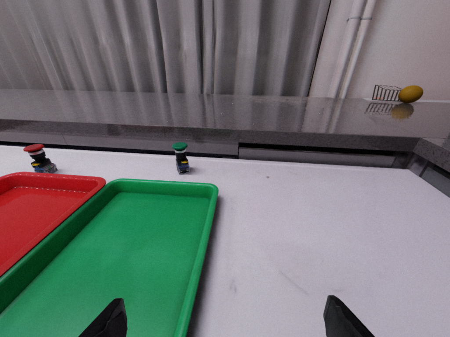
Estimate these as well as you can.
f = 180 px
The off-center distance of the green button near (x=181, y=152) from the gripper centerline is 10.8 cm left.
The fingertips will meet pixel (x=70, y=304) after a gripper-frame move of 18.8 cm left, 13.0 cm down and 10.1 cm forward.
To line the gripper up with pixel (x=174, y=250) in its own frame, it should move 8.0 cm left and 11.2 cm down.
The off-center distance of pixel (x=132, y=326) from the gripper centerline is 10.4 cm left.
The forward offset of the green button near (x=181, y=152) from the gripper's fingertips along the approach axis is 38.4 cm.
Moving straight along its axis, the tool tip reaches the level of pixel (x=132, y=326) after 8.1 cm.
